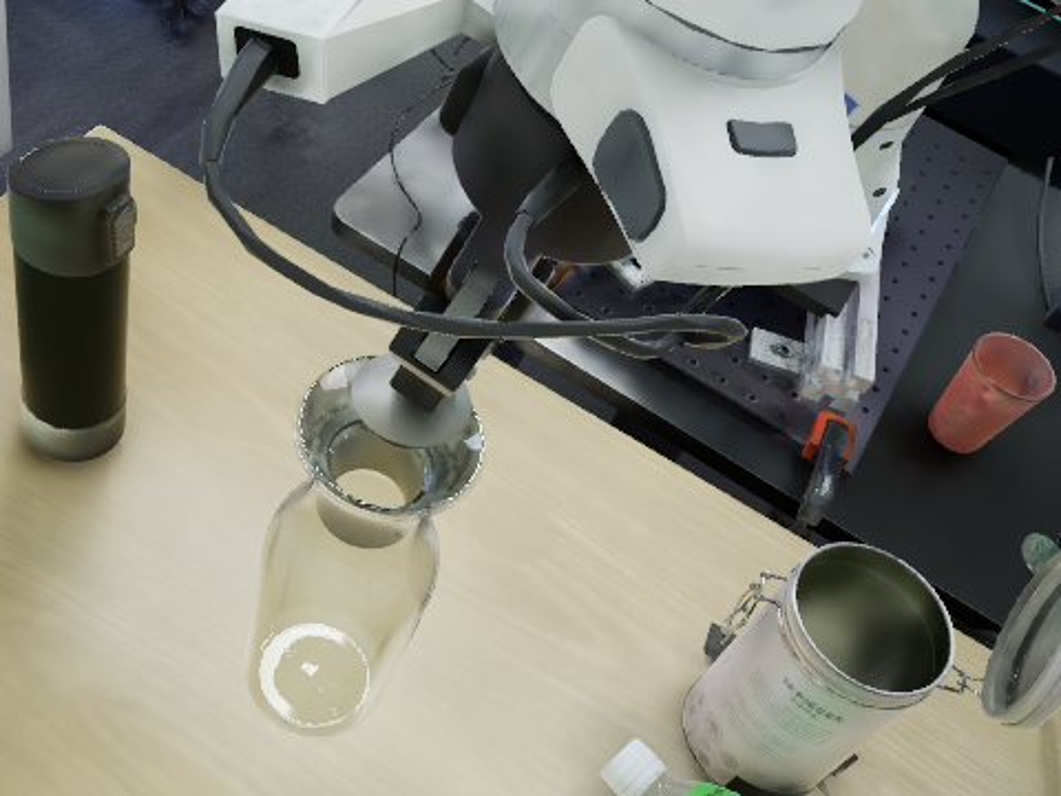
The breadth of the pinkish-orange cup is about 2.2 inches.
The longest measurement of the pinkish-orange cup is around 3.7 inches.
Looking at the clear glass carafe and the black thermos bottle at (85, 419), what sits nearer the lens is the clear glass carafe.
